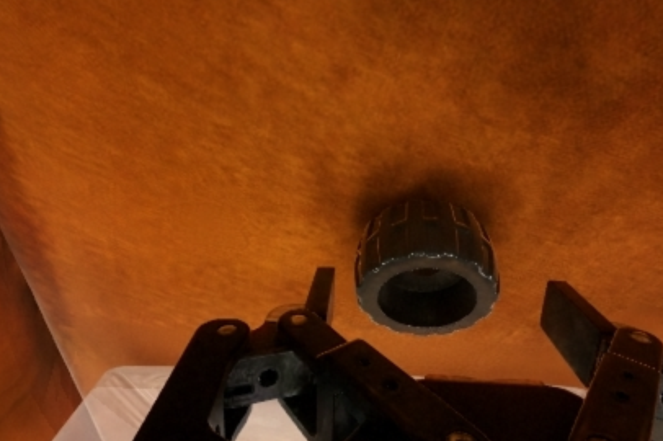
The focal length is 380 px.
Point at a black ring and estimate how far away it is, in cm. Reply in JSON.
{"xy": [433, 242], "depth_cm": 14.0}
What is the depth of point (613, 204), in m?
0.158
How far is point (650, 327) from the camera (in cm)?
21.2
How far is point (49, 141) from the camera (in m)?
0.161
